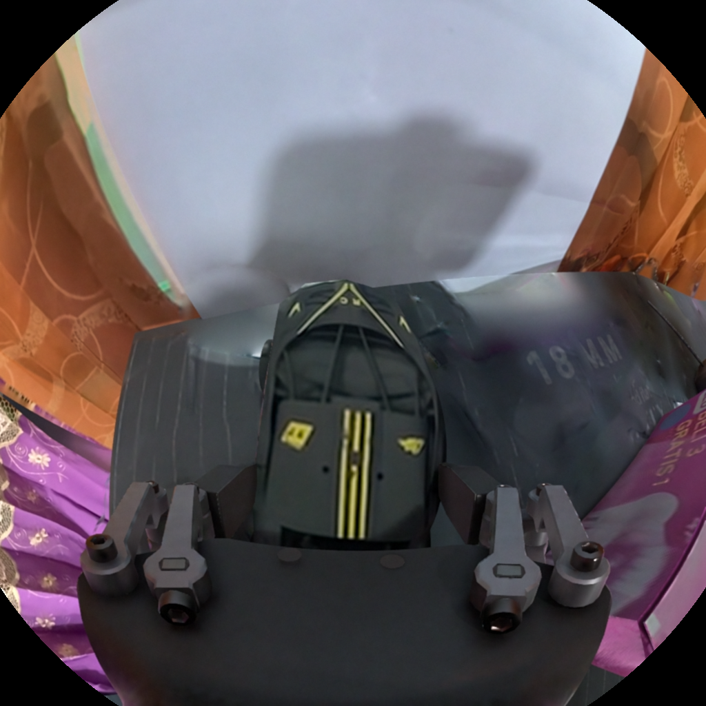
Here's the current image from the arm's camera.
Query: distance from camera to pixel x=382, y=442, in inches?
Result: 4.3 in
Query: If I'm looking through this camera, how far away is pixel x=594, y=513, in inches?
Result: 5.4 in
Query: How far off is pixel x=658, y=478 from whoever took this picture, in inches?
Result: 4.1 in
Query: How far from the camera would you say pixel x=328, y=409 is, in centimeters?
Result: 11.6 cm
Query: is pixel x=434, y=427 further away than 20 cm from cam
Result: no
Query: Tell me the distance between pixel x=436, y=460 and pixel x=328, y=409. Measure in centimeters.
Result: 5.2 cm
